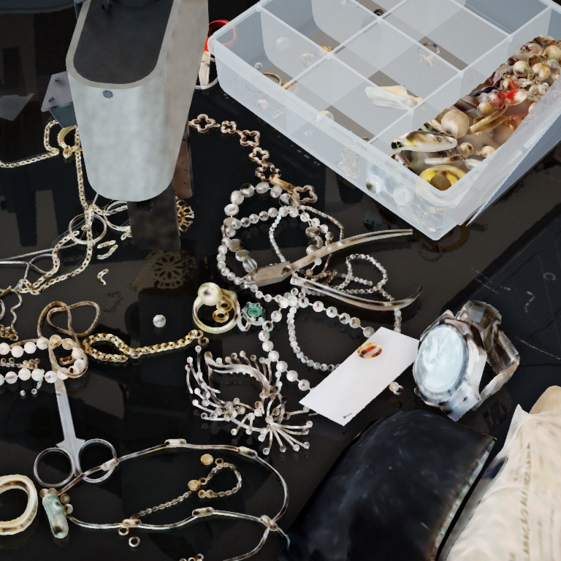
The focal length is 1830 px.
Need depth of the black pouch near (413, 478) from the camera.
93.7 cm.

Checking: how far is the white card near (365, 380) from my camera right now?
100.1 cm.

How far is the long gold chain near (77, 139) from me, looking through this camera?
111.8 cm.

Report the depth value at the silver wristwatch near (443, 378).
97.8 cm.

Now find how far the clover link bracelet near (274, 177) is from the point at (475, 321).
15.9 cm.

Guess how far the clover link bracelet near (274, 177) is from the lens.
110.1 cm.

